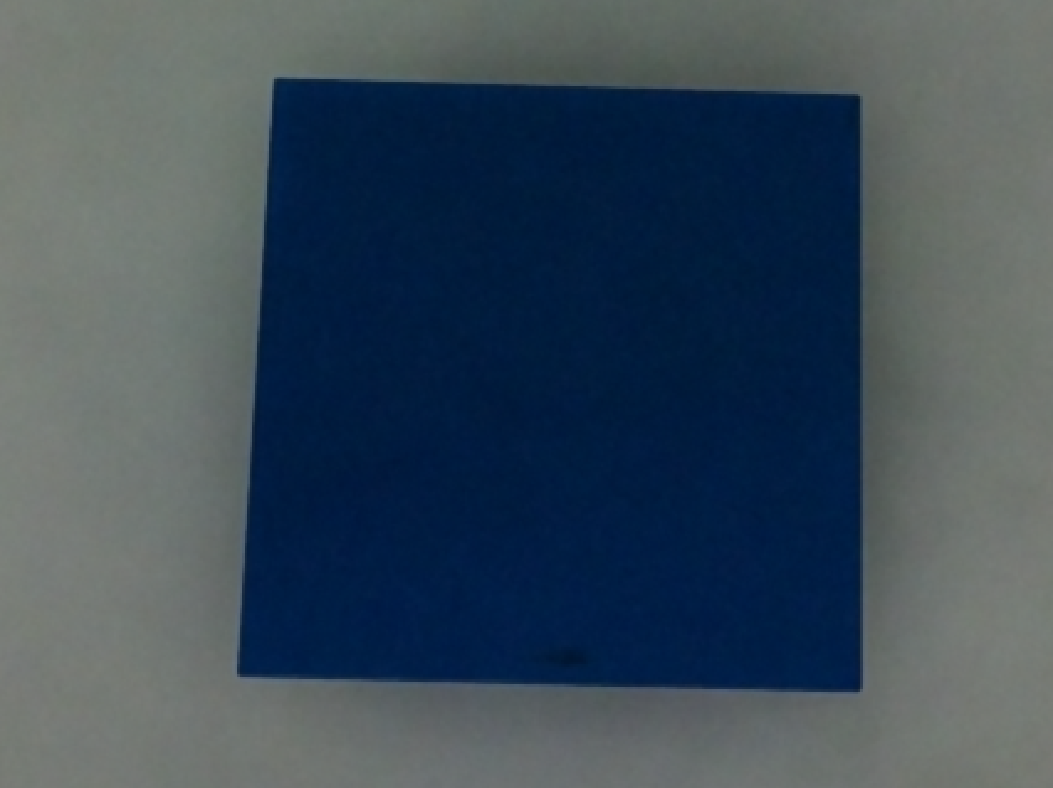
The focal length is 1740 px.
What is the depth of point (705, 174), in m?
0.147
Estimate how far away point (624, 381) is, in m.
0.144
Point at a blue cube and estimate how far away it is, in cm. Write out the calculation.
Pixel: (549, 272)
Opposite edges: (255, 377), (862, 392)
Size in pixels = sqrt((862 - 255)^2 + (392 - 377)^2) = 607 px
Actual size: about 5.0 cm
Distance from the camera = focal length * actual size / size in pixels = 1740 * 5.0 / 607 = 14.3 cm
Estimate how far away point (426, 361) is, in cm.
14.4
